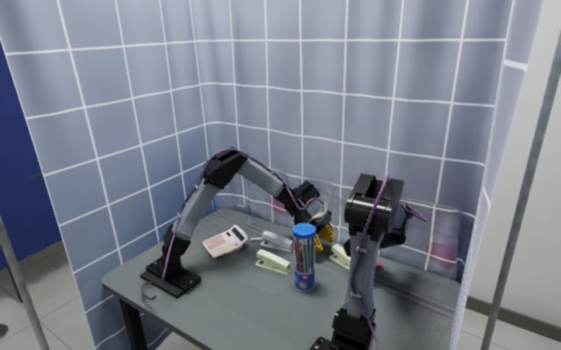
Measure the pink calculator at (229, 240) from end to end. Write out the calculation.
Real span ≈ 14.7 cm
Edges: (208, 252), (245, 232)
Span in the image = √((245 - 208)² + (252 - 232)²) = 42 px
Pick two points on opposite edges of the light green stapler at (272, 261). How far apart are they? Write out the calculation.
Real span ≈ 11.9 cm
Edges: (256, 256), (290, 268)
Span in the image = √((290 - 256)² + (268 - 256)²) = 36 px
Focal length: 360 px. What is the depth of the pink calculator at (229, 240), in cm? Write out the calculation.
Depth = focal length × real span / span in the image = 360 × 14.7 / 42 = 126.0 cm
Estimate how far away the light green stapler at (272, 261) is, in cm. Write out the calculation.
Depth = focal length × real span / span in the image = 360 × 11.9 / 36 = 119.0 cm
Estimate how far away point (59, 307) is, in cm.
211.0
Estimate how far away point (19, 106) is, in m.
1.933
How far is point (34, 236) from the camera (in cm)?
210.1
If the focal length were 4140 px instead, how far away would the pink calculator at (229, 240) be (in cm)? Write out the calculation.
Depth = focal length × real span / span in the image = 4140 × 14.7 / 42 = 1449.0 cm
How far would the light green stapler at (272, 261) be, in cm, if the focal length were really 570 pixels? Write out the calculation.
Depth = focal length × real span / span in the image = 570 × 11.9 / 36 = 188.4 cm
